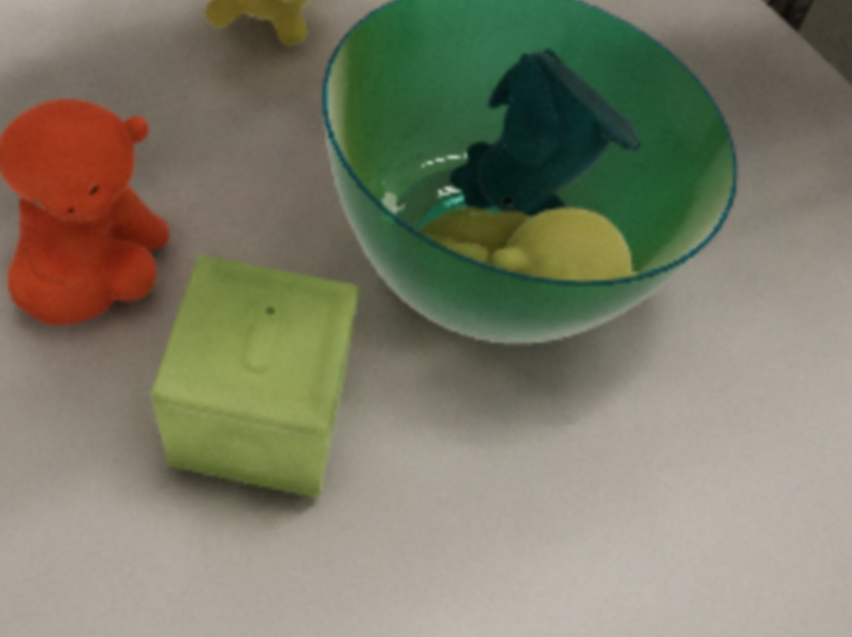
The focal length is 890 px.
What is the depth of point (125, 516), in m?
0.281
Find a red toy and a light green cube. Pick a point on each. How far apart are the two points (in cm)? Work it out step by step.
Red toy: pixel (52, 168), depth ≈ 27.2 cm
Light green cube: pixel (270, 349), depth ≈ 26.5 cm
Offset across the image ≈ 9.7 cm
Depth offset = 27.2 − 26.5 = 0.7 cm
Distance = √(offset across the image² + depth offset²) = √(9.7² + 0.7²) = 9.7 cm
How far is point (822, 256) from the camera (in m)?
0.409
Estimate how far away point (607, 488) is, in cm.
31.9
